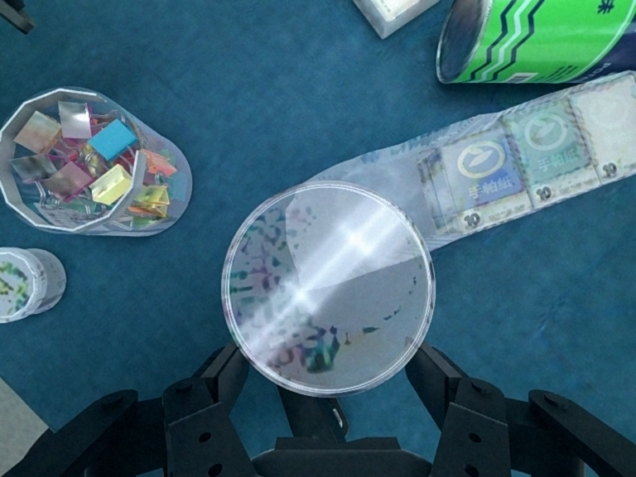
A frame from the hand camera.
Input: What's the 3D distance the spot at pixel column 171, row 408 to the binder clip @ column 117, row 136?
Output: 0.175 m or so.
Input: I want to know how far the spot at pixel column 537, row 397 is from the camera.
Output: 0.069 m or so.
Input: Depth of the spot at pixel column 455, row 46 minus depth of the spot at pixel column 3, row 135?
Output: Around 0.037 m deeper.
Input: What's the z-distance of the binder clip @ column 117, row 136 from the camera?
Output: 0.151 m from the camera.
Input: Distance from the spot at pixel column 572, row 43 to the spot at pixel column 3, row 135?
Output: Roughly 0.393 m.
Input: Find the depth of the spot at pixel column 453, row 31.
Output: Around 0.185 m.
Input: What's the distance to the spot at pixel column 572, row 43 from the camera position?
Output: Close to 0.155 m.
